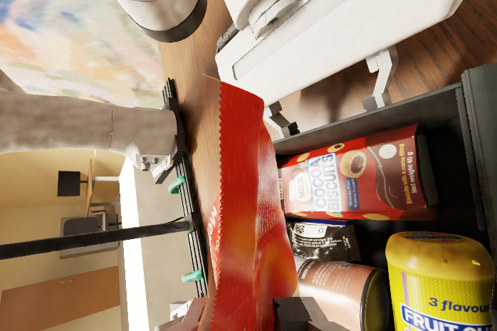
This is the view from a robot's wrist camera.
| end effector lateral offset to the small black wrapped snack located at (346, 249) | right: 92 mm |
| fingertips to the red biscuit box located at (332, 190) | 154 mm |
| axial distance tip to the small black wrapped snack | 119 mm |
